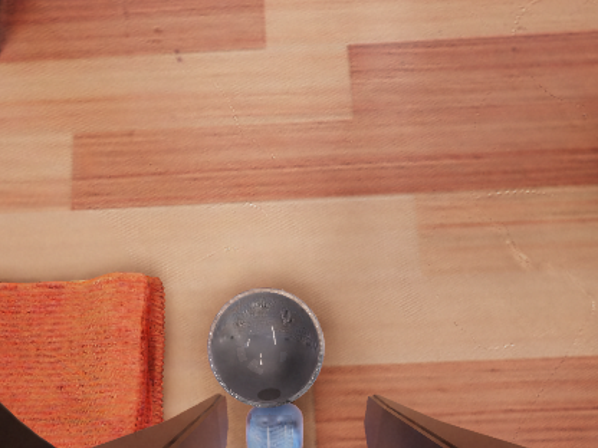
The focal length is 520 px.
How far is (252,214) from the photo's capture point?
18.9cm

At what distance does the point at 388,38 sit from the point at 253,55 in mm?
52

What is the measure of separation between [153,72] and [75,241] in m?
0.071

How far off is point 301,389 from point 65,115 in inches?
5.31

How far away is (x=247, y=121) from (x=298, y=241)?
1.96 inches

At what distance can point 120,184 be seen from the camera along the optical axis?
0.192m

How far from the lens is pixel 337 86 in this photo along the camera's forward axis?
0.201 meters

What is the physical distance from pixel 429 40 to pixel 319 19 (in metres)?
0.043

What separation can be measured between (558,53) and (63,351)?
0.209 metres

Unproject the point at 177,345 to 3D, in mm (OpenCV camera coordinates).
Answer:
(-42, 42, 177)

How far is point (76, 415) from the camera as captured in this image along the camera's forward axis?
166 millimetres

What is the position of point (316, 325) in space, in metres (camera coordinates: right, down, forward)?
(0.005, 0.031, 0.159)

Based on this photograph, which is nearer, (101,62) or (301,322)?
(301,322)

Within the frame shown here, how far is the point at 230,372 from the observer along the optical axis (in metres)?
0.167

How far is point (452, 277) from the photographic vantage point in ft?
0.602

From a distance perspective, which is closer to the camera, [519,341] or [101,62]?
[519,341]

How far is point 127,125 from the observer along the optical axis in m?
0.197

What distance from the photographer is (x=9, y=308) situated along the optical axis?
0.175 metres

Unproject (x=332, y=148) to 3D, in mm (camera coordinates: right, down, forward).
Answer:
(12, -28, 195)

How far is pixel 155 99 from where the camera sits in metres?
0.200
